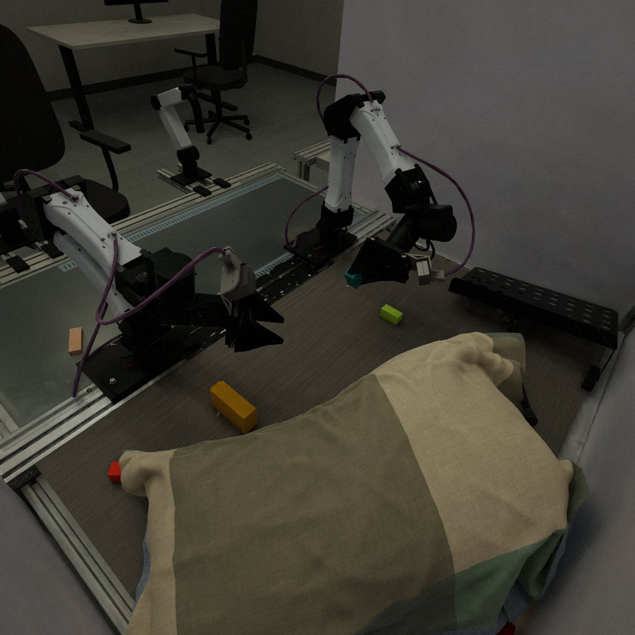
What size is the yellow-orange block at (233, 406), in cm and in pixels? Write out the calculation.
Real size ≈ 11.2 cm
Edges: (211, 387), (255, 425)
Size in the image = √((255 − 211)² + (425 − 387)²) = 58 px
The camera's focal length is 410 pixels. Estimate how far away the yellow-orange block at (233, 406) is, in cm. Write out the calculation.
Depth = focal length × real size ÷ size in the image = 410 × 11.2 ÷ 58 = 79.2 cm
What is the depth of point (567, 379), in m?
0.955
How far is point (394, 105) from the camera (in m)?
1.225
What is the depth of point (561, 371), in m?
0.970
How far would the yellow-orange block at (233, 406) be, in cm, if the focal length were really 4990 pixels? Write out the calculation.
Depth = focal length × real size ÷ size in the image = 4990 × 11.2 ÷ 58 = 963.6 cm
